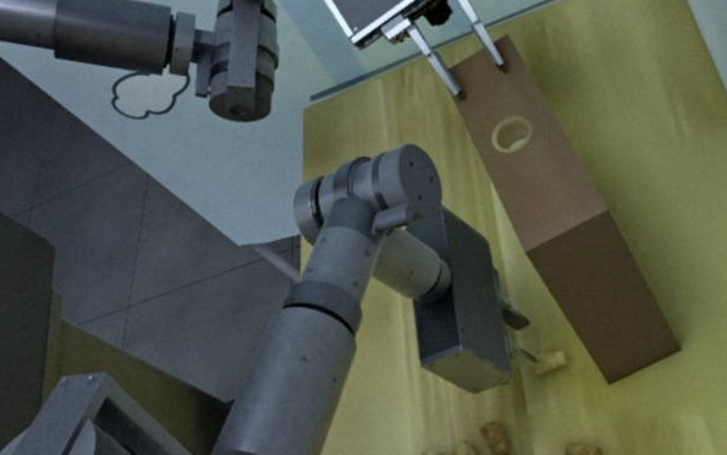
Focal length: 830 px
- What distance separates the tan cork at pixel 469,454 from the camera, in centimetres? Round it.
- Its depth is about 85 cm.
- What's the z-distance of the brown wooden box at pixel 506,125 from the camera, in centimetres? Round it.
- 71 cm from the camera.
- What's the distance from my viewpoint to the spot at 518,16, in centimetres? Round it.
- 116 cm or so.
- Estimate the camera's range to the spot at 12,357. In centimetres, please. Round it.
- Close to 75 cm.
